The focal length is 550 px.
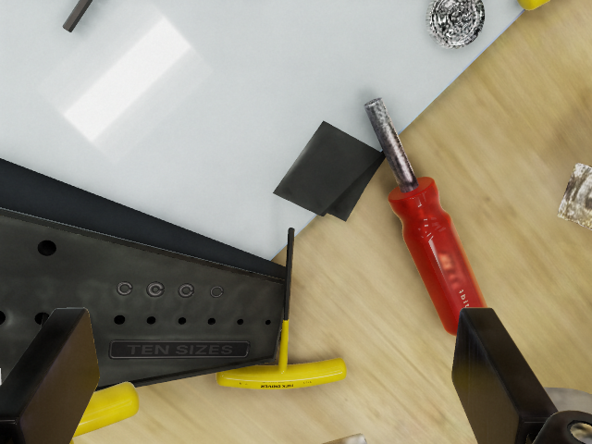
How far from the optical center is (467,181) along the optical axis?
13.14 inches

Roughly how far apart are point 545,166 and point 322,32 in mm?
159

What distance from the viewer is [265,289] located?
31.4 cm

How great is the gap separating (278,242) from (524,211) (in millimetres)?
155

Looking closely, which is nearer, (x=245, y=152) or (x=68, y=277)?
(x=68, y=277)

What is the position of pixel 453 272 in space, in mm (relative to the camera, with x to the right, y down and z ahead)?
(90, 29, 316)

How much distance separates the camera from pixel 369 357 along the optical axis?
35.8 centimetres

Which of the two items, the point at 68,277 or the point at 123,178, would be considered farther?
the point at 123,178

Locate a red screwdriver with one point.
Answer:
(422, 195)

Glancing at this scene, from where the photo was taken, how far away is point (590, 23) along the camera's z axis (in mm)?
317

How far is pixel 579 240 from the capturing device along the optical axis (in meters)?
0.355

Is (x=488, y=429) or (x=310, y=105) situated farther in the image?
(x=310, y=105)

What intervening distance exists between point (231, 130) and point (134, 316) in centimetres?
11.3

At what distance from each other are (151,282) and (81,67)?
11.7 cm

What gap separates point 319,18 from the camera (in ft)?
0.960

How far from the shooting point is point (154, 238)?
0.292 meters

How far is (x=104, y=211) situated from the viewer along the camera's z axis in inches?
11.48

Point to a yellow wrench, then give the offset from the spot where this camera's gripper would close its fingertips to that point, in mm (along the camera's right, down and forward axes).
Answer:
(308,375), offset (13, 71, 195)

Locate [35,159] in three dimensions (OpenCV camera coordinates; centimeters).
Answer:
(-13.8, -3.3, 29.3)
